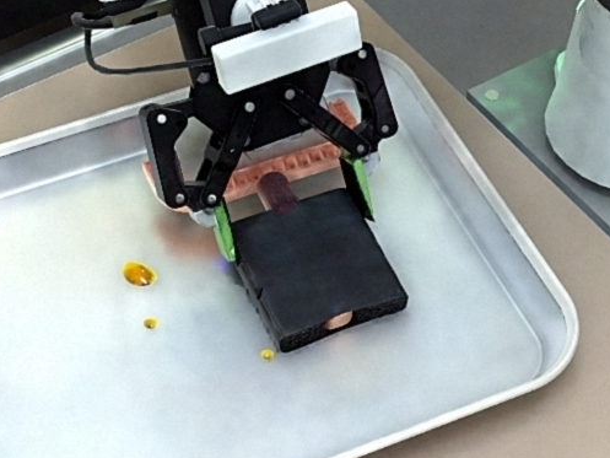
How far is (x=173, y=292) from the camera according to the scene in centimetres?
82.9

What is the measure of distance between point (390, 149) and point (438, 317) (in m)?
0.139

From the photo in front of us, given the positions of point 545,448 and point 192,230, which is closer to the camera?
point 545,448

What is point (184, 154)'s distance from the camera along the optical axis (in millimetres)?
845

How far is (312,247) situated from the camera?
820 mm

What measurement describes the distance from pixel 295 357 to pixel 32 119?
0.270 meters

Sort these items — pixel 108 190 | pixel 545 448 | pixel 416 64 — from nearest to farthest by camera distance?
pixel 545 448 < pixel 108 190 < pixel 416 64

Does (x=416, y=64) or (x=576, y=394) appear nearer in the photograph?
(x=576, y=394)

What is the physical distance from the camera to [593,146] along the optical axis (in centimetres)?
103.1

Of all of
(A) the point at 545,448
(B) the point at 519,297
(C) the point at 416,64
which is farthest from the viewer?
(C) the point at 416,64

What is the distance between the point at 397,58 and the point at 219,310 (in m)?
0.218

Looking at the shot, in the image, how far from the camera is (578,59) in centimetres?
101.5

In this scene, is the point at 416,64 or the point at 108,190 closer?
the point at 108,190

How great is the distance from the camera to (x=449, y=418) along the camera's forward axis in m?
0.733

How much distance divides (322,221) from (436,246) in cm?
7.3

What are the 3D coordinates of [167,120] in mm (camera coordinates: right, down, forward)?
(-78, -61, 779)

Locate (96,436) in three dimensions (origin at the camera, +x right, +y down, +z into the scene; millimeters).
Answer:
(-115, 114, 765)

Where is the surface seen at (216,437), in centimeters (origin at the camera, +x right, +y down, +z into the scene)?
(-4.9, 11.4, 76.3)

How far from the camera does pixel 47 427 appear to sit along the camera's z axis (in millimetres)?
770

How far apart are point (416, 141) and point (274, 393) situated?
21.1 cm

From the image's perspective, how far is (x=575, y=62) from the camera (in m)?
1.023

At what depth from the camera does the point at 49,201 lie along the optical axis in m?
0.881

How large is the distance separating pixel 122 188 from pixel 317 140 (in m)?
0.130
